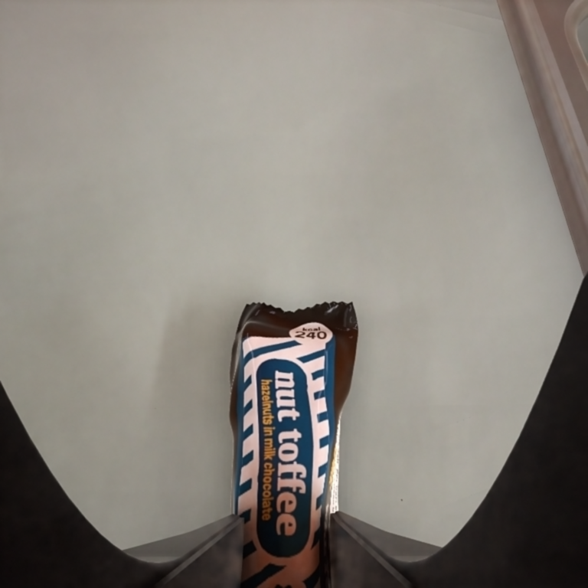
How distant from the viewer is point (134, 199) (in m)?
0.215

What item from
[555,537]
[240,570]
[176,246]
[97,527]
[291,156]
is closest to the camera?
[555,537]

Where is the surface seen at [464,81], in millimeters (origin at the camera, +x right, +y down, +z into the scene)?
(86, -107, 255)

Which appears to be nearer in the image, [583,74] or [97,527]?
[97,527]

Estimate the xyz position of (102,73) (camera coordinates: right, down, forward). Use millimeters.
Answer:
(-95, -110, 253)

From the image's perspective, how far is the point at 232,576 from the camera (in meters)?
0.093

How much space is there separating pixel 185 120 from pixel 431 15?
152 mm

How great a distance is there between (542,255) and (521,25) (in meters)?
0.148

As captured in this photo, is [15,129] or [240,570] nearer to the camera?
[240,570]

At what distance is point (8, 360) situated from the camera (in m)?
0.179

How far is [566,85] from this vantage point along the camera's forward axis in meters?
0.253

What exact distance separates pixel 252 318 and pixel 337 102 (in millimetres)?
146

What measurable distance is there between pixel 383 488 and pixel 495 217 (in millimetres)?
122

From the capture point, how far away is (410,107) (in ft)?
0.805

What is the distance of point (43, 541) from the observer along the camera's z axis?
0.099ft

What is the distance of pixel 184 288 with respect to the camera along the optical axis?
19.5 centimetres

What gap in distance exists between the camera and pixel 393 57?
26.3 cm
